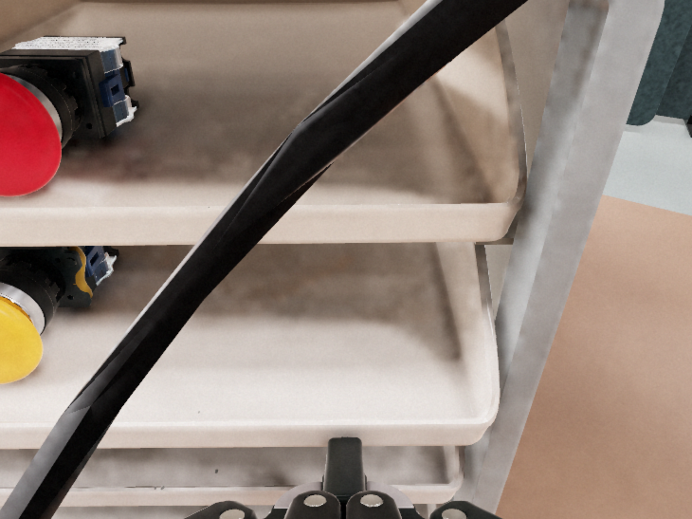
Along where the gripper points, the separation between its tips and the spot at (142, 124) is 0.046 m.
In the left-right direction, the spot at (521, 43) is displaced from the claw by 0.060 m right.
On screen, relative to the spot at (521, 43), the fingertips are lower.
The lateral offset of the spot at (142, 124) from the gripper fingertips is 0.083 m left.
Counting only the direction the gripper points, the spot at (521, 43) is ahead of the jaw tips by 0.011 m.
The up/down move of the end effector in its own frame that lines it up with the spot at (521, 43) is 0.139 m up.
